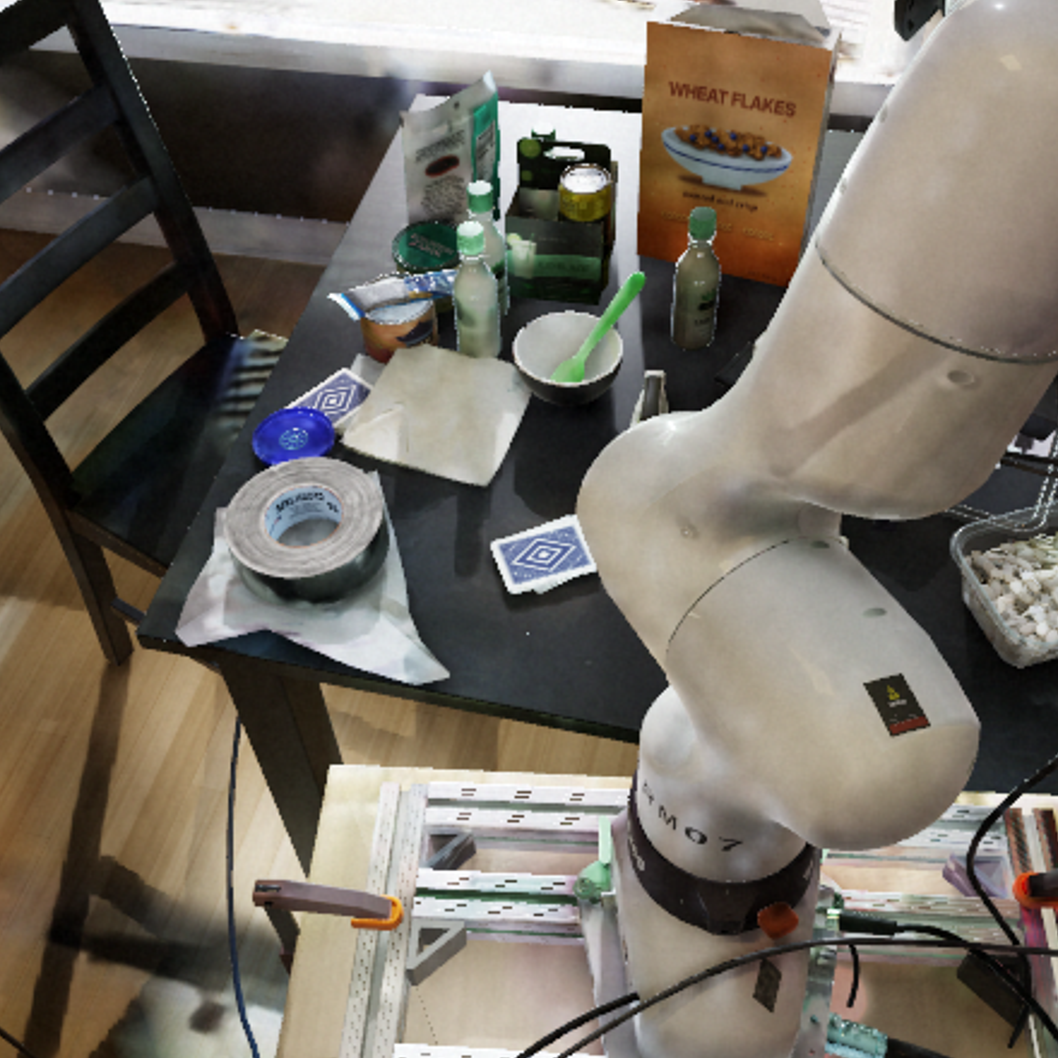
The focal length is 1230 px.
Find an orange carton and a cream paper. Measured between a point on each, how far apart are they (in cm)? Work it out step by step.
Orange carton: pixel (773, 58), depth ~ 121.9 cm
Cream paper: pixel (472, 424), depth ~ 130.2 cm
Difference in the image plane ~ 46.1 cm
Depth difference = 130.2 - 121.9 = 8.3 cm
Straight-line distance = sqrt(difference in the image plane**2 + depth difference**2) = sqrt(46.1**2 + 8.3**2) = 46.8 cm
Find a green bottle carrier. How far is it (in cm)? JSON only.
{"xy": [547, 268], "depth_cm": 139.2}
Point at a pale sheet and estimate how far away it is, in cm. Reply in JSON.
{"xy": [227, 611], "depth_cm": 117.2}
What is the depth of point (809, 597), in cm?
55.6
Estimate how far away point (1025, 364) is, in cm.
45.3
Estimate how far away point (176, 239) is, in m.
1.735
